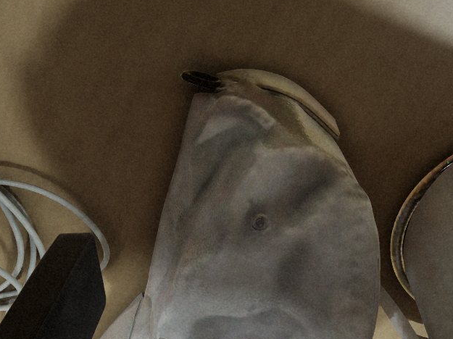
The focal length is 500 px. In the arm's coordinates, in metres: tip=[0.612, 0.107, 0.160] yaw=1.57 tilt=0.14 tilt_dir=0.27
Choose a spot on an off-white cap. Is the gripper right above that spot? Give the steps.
Off-white cap: pixel (273, 176)
Going straight down, the gripper lands at: (267, 63)
Offset right in the picture ≈ 0.000 m
Offset up in the picture ≈ -0.022 m
Picture right, in the arm's axes = (cos(yaw), sin(yaw)) = (cos(1.57), sin(1.57)) = (0.001, 1.000)
Picture up, in the arm's axes = (-sin(yaw), cos(yaw)) = (-1.000, 0.001)
Move = offset right * picture right + offset up * picture up = 0.000 * (0.001, 1.000) + (-0.022) * (-1.000, 0.001) = (0.022, 0.000) m
Goal = tip + move = (0.612, 0.107) + (0.022, 0.000) = (0.634, 0.107) m
Length of the move = sqrt(0.022^2 + 0.000^2) = 0.022 m
Lined up (within 0.02 m)? 0.022 >= 0.02, so no
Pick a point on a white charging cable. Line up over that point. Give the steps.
White charging cable: pixel (0, 194)
Going straight down, the gripper lands at: (267, 63)
Offset right in the picture ≈ -0.126 m
Offset up in the picture ≈ -0.056 m
Picture right, in the arm's axes = (cos(yaw), sin(yaw)) = (cos(1.57), sin(1.57)) = (0.001, 1.000)
Picture up, in the arm's axes = (-sin(yaw), cos(yaw)) = (-1.000, 0.001)
Move = offset right * picture right + offset up * picture up = -0.126 * (0.001, 1.000) + (-0.056) * (-1.000, 0.001) = (0.056, -0.126) m
Goal = tip + move = (0.612, 0.107) + (0.056, -0.126) = (0.668, -0.019) m
Length of the move = sqrt(0.056^2 + (-0.126)^2) = 0.138 m
Lined up to begin with (within 0.02 m)? 0.138 >= 0.02, so no
